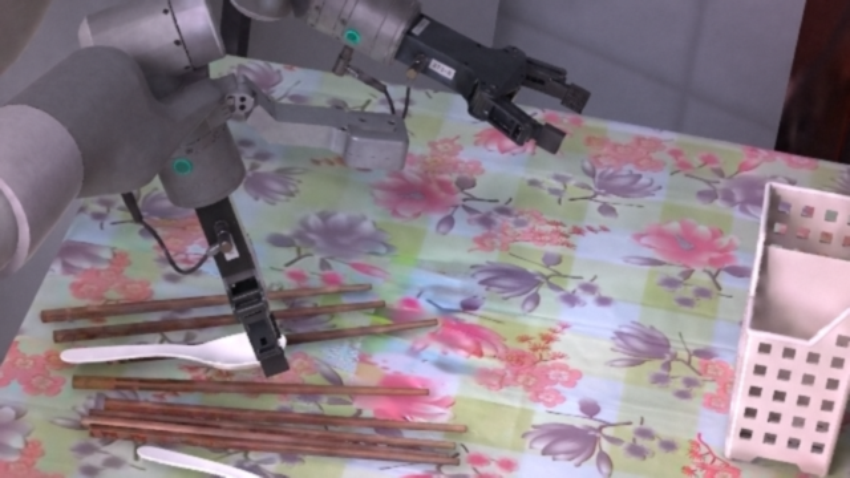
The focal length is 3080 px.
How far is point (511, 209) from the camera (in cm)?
251.4
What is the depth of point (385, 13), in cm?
239.6
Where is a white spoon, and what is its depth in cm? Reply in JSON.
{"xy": [217, 353], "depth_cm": 225.9}
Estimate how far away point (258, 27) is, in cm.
321.8
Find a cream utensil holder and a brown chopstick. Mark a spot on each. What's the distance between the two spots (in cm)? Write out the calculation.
Cream utensil holder: at (802, 347), depth ≈ 217.3 cm
Brown chopstick: at (137, 381), depth ≈ 221.2 cm
Difference across the image ≈ 47.4 cm
Depth difference = 221.2 - 217.3 = 3.9 cm
Distance = sqrt(difference across the image^2 + depth difference^2) = sqrt(47.4^2 + 3.9^2) = 47.6 cm
